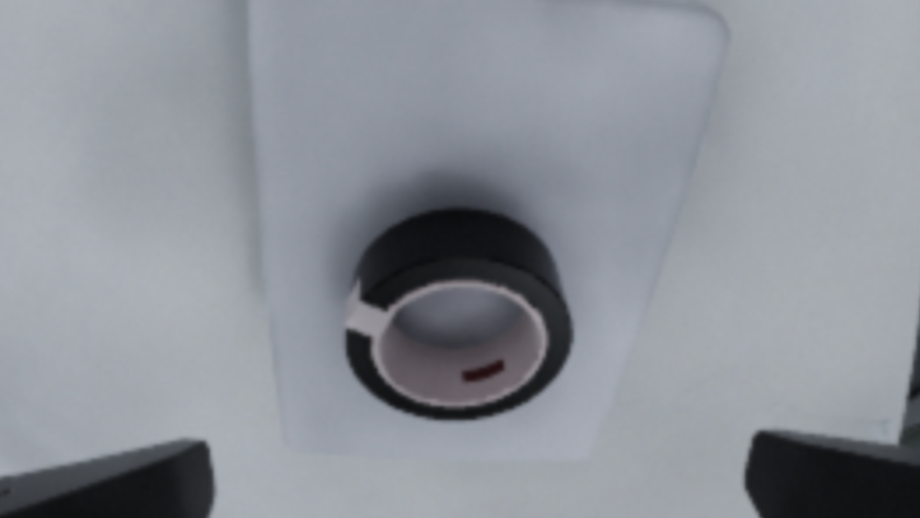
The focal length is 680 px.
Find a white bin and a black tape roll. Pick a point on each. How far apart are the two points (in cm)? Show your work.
White bin: at (536, 110), depth ≈ 14.3 cm
Black tape roll: at (411, 264), depth ≈ 14.4 cm
Offset across the image ≈ 4.3 cm
Depth offset = 14.4 - 14.3 = 0.1 cm
Straight-line distance = √(offset across the image² + depth offset²) = √(4.3² + 0.1²) = 4.3 cm
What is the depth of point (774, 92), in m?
0.195
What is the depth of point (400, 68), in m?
0.137
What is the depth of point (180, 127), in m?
0.204
